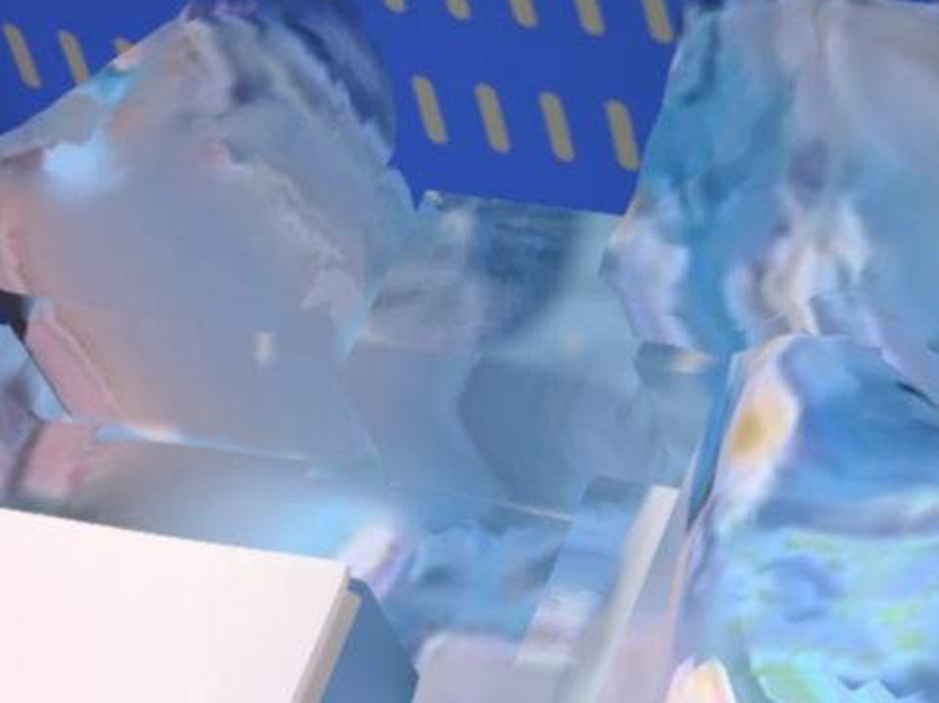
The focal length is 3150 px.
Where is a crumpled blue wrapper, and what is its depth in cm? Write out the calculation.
Pixel: (265, 176)
Edge pixels: (25, 123), (381, 176)
Span in the image = sqrt((381 - 25)^2 + (176 - 123)^2) = 360 px
True span ≈ 11.6 cm
Depth = focal length * true span / span in the image = 3150 * 11.6 / 360 = 101.5 cm
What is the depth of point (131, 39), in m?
1.061
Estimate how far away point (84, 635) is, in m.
0.933
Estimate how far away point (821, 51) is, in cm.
86.5
